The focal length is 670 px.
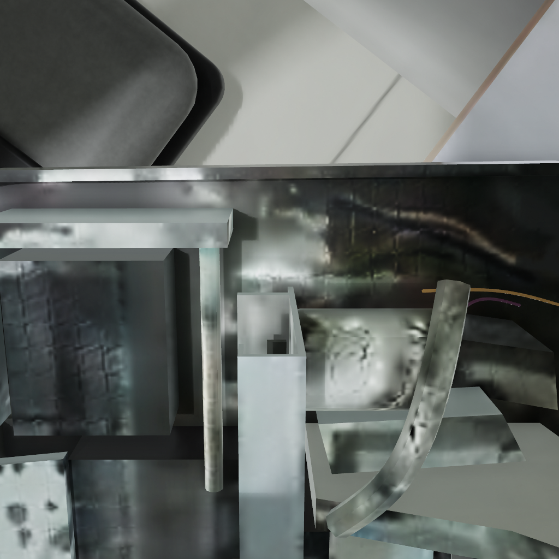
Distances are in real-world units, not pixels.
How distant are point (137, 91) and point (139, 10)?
0.121 m

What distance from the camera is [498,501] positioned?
188 millimetres

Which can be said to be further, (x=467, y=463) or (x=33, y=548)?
(x=33, y=548)

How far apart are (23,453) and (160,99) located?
339 millimetres

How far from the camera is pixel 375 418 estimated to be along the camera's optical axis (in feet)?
0.595

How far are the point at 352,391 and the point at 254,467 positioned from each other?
3.5cm

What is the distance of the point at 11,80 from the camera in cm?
50.2

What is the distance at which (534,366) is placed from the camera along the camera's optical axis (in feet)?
0.652

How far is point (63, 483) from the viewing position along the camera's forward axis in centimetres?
20.8

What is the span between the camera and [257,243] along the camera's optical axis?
22.3 centimetres

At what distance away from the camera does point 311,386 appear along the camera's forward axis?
15.9 centimetres

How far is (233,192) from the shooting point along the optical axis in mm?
219

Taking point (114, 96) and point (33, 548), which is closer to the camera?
point (33, 548)

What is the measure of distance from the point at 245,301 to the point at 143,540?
0.097 metres

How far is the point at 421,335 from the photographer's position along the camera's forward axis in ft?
0.525

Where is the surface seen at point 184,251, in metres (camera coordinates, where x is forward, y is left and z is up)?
(0.223, 0.032, 0.009)

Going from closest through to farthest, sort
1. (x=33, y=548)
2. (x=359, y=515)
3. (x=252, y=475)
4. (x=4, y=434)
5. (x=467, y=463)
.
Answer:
(x=252, y=475)
(x=359, y=515)
(x=467, y=463)
(x=33, y=548)
(x=4, y=434)

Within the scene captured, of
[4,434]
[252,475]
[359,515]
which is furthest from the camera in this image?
[4,434]

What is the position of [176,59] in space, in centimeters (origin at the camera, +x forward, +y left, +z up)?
(51.5, 8.0, 17.0)

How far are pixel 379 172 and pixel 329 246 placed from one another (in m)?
0.034

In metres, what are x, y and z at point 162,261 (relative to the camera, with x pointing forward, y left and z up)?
(0.200, 0.035, 0.005)

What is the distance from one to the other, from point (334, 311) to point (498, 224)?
8.6 cm

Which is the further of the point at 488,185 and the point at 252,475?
the point at 488,185
